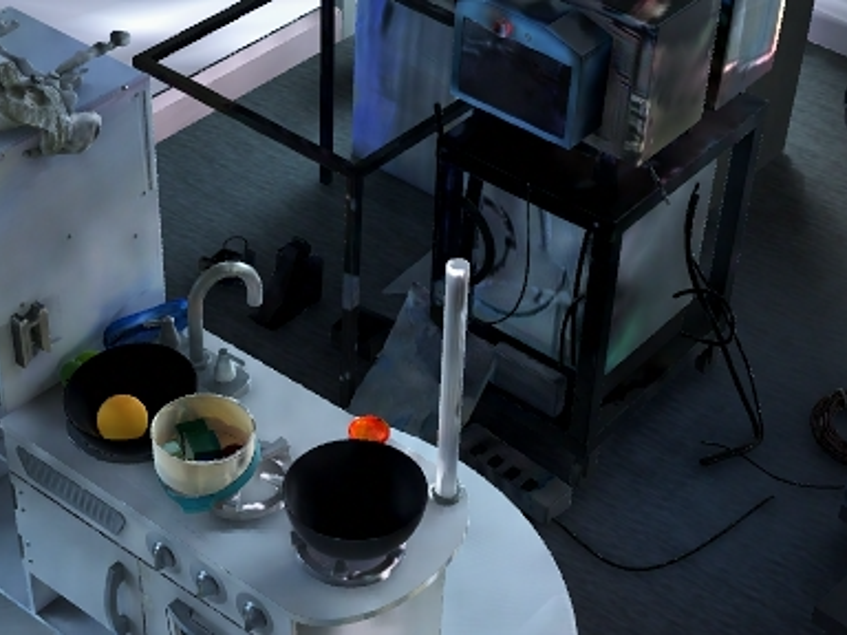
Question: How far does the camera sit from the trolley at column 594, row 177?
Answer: 11.6 feet

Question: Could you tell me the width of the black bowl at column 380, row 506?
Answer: 0.6 feet

